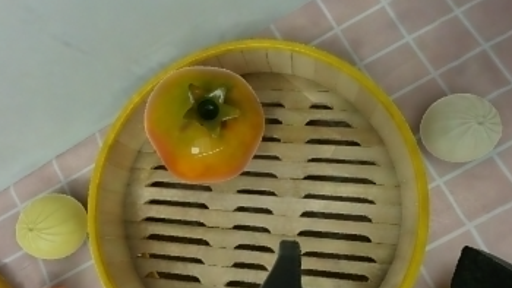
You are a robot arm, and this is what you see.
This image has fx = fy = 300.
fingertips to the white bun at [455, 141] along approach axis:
113 mm
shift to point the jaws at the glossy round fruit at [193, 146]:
84 mm to the left; 29 mm up
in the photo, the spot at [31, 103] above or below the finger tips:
above
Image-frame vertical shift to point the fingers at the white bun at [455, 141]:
up
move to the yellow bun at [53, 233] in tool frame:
211 mm to the left; 52 mm down; 101 mm forward
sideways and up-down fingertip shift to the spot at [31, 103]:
217 mm to the left; 44 mm up
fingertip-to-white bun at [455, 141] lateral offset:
88 mm to the right
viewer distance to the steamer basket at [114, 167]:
227 mm
